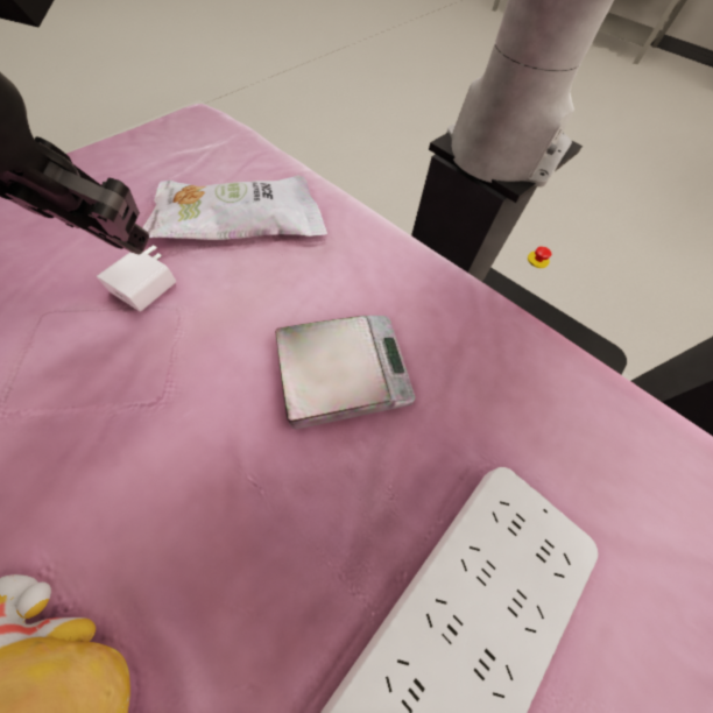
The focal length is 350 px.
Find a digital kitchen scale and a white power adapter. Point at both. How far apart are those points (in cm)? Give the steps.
Digital kitchen scale: at (326, 364), depth: about 33.4 cm
White power adapter: at (142, 270), depth: about 36.3 cm
Offset across the image: about 21.8 cm
Depth offset = 36.3 - 33.4 = 2.9 cm
Distance = sqrt(offset across the image^2 + depth offset^2) = sqrt(21.8^2 + 2.9^2) = 22.0 cm
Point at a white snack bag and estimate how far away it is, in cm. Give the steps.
Location: (281, 210)
Edge pixels: (152, 212), (316, 205)
Apparent span = sqrt((316 - 152)^2 + (212 - 205)^2) = 164 px
True span: about 20.2 cm
Distance = focal length * true span / apparent span = 350 * 20.2 / 164 = 43.1 cm
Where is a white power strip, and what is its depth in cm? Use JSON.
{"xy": [474, 628], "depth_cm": 23.2}
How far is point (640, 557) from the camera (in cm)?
28.7
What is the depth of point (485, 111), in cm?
47.4
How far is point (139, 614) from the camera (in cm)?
24.6
